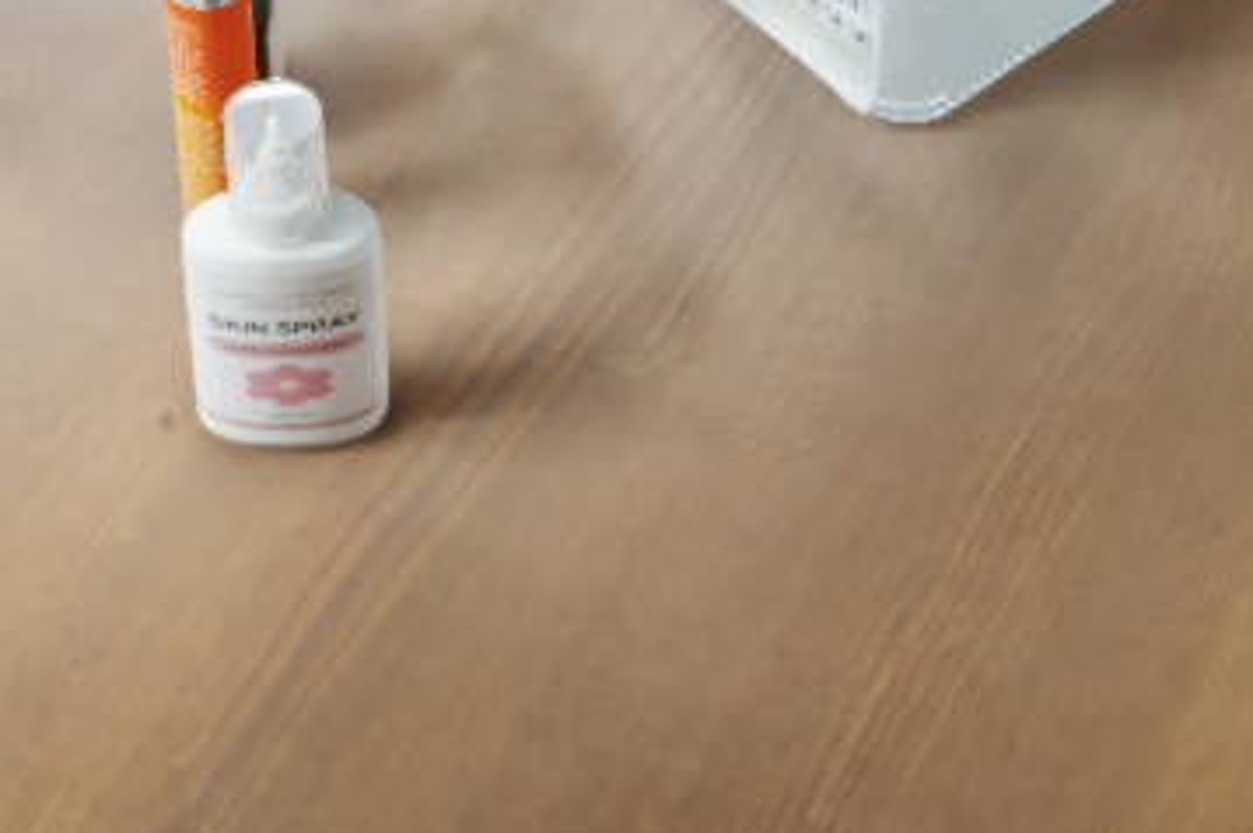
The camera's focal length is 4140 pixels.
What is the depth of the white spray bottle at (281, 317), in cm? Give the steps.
Actual size ≈ 6.2 cm
Opposite edges: (189, 323), (384, 312)
Apparent size = √((384 - 189)² + (323 - 312)²) = 195 px
Depth = focal length · actual size / apparent size = 4140 · 6.2 / 195 = 131.6 cm
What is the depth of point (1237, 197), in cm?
146.1
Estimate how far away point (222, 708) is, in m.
1.28
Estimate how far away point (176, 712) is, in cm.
128.3
